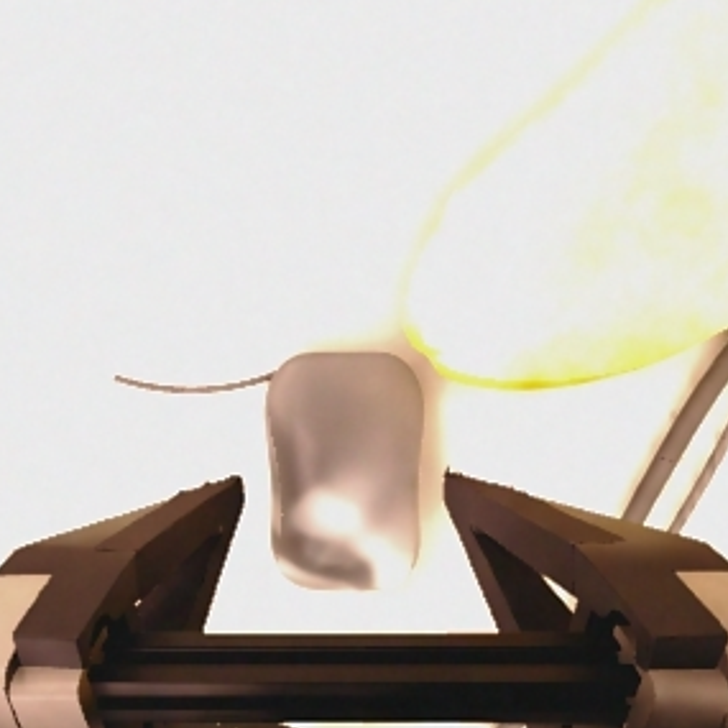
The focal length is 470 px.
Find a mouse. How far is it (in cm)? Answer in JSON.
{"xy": [358, 496], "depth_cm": 16.3}
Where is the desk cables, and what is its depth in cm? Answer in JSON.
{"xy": [660, 461], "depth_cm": 18.6}
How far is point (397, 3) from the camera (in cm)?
15.6
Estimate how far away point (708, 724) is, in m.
0.071
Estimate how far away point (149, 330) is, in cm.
18.6
